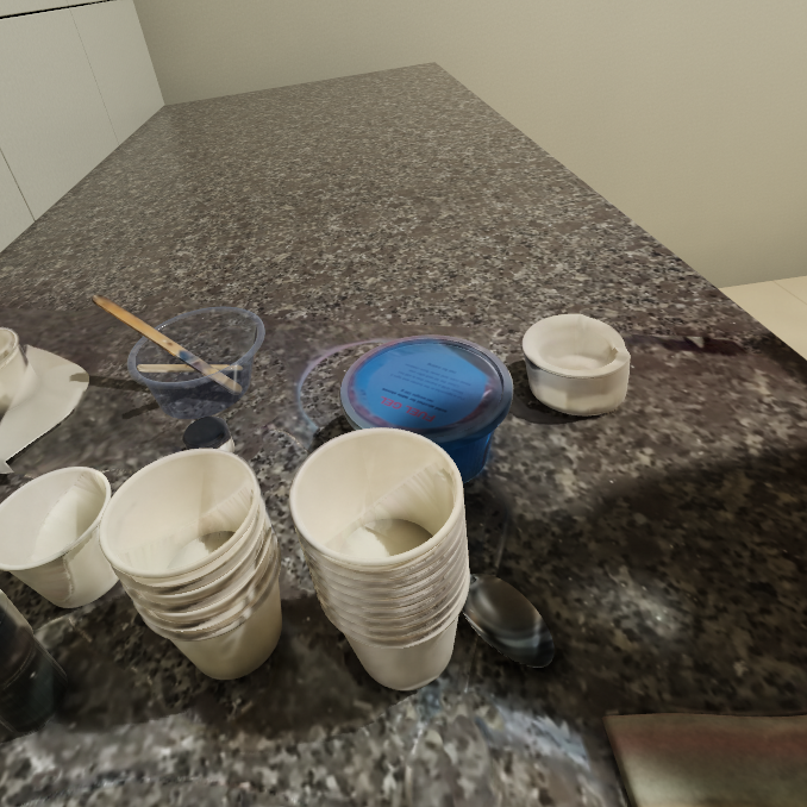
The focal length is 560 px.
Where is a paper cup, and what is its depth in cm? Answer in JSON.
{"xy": [61, 514], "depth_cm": 28.7}
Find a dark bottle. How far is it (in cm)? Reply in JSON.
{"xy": [24, 693], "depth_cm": 21.1}
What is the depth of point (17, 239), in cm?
71.8
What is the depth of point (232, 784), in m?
0.20
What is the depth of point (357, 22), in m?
1.34
